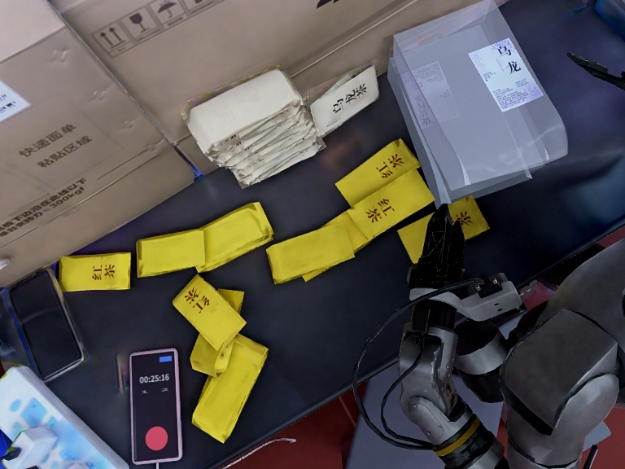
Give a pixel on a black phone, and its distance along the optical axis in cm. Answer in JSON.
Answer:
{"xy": [59, 343], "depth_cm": 78.4}

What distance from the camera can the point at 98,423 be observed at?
0.766m

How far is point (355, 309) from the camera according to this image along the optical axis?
2.519ft

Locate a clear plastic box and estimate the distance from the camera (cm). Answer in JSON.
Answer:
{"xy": [461, 77], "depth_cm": 70.9}

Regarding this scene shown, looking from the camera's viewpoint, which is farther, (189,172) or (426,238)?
(189,172)

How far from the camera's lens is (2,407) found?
75.1cm

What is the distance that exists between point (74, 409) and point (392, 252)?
1.749 feet

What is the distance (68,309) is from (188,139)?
0.328 metres

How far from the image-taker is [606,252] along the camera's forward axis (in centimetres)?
50.9

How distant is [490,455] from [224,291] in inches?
16.74

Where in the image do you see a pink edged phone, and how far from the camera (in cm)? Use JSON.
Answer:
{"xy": [151, 383], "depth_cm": 76.2}

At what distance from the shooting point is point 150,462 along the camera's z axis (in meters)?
0.739

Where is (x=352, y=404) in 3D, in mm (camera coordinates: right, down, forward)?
(115, 483, 1471)

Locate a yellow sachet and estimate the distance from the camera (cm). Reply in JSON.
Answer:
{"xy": [220, 407], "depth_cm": 71.8}

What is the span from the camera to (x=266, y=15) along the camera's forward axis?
576 millimetres

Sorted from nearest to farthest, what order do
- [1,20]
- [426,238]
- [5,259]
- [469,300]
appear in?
[1,20]
[469,300]
[426,238]
[5,259]

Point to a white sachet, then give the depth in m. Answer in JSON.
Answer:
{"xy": [233, 116], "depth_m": 0.645}

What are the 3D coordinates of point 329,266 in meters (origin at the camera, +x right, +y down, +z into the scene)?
(0.026, 0.048, 0.775)

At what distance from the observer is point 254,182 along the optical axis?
31.27 inches

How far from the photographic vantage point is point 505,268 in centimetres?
76.1

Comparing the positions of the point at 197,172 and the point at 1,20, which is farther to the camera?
the point at 197,172

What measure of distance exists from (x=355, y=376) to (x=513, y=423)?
169 millimetres
